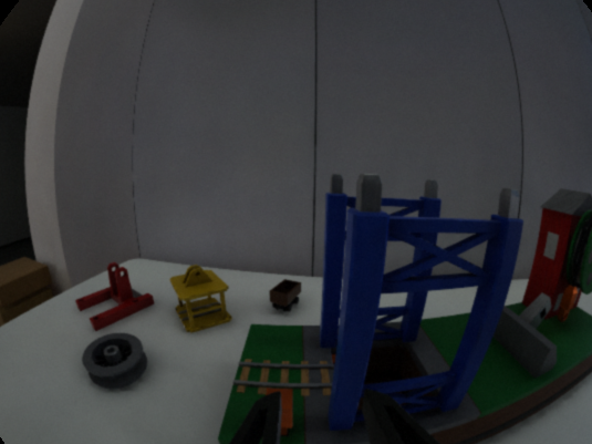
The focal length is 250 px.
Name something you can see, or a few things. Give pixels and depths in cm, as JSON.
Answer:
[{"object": "cage", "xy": [208, 313], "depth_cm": 29.1}, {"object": "carton", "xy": [27, 281], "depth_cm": 59.6}, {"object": "sheave", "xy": [116, 373], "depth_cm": 14.8}, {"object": "tub", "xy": [284, 287], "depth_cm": 34.5}]

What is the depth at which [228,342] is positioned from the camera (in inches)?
9.67

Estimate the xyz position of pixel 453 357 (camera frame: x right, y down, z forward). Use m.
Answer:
(0.117, 0.099, 0.141)

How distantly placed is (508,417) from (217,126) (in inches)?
21.08

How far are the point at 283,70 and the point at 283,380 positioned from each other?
0.436 meters

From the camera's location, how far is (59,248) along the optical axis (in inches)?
27.98

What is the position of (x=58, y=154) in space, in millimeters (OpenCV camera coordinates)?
(-744, -220, 515)

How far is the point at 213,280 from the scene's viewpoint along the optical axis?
0.294 m

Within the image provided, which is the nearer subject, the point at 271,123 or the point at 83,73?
the point at 271,123

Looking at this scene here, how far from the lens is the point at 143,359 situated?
19.0 centimetres

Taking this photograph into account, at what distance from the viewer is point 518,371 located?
0.106m

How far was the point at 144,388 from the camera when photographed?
161 millimetres

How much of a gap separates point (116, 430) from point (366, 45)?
1.908 feet

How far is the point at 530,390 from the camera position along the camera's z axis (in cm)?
8.6

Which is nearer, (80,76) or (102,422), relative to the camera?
(102,422)

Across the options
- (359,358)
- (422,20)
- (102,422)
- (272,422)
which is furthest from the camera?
(422,20)

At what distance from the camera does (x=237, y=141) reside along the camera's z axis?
41.5cm

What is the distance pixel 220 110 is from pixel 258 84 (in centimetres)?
8.1
